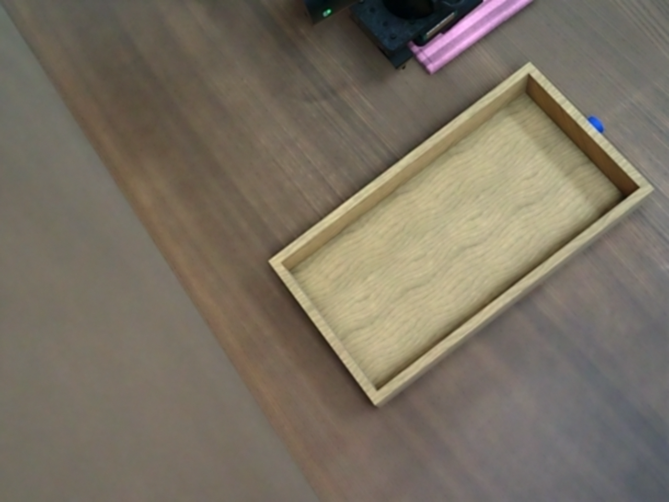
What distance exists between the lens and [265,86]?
0.757 m

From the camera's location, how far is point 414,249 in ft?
2.245

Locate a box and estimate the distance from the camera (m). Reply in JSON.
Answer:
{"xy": [495, 235], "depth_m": 0.676}

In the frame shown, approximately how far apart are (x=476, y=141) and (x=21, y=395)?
0.501m

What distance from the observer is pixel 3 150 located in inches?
19.74

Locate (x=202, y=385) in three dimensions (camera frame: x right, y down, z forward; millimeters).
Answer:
(-100, 101, 556)

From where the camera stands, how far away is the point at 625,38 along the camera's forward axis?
70.8 centimetres

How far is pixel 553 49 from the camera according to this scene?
717 mm

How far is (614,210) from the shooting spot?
62.5cm

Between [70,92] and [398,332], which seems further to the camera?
[70,92]

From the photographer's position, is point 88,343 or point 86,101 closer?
point 88,343

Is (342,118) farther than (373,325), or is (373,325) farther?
(342,118)

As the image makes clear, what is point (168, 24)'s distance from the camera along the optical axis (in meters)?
0.795

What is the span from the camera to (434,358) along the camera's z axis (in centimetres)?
61.8

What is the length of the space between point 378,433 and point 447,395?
0.226 ft

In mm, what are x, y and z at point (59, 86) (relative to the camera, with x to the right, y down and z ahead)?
(-297, -178, 797)

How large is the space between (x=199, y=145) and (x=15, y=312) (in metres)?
0.419

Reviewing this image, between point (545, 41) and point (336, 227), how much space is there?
278mm
